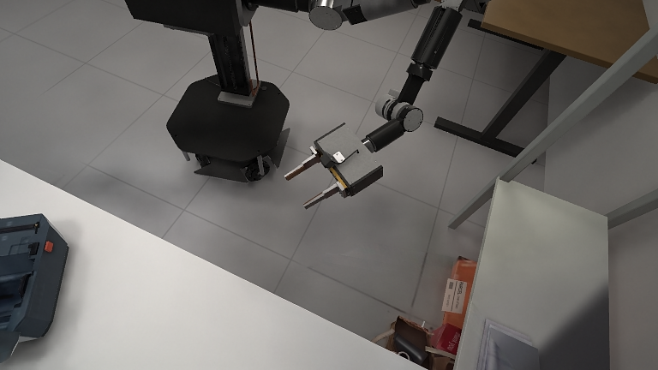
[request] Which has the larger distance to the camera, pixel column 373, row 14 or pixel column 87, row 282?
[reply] My answer is pixel column 373, row 14.
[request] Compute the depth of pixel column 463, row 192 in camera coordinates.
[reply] 5.8 feet or so.
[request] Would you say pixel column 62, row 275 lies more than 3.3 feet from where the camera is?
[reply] no
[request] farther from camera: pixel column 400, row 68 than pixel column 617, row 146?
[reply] yes
